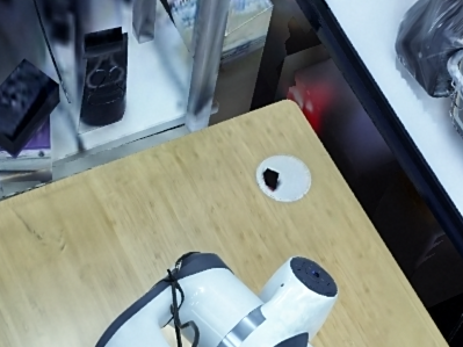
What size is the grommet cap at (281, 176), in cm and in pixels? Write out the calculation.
Physical size ≈ 8.8 cm
Edges: (257, 176), (309, 176)
Apparent size = 309 - 257 = 52 px
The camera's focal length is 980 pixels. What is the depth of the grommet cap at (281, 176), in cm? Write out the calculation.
Depth = focal length * physical size / apparent size = 980 * 8.8 / 52 = 165.8 cm
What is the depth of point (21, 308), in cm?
148.4
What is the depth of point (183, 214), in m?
1.587
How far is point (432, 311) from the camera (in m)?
2.452
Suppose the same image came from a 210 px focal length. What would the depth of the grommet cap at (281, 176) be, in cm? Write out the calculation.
Depth = focal length * physical size / apparent size = 210 * 8.8 / 52 = 35.5 cm
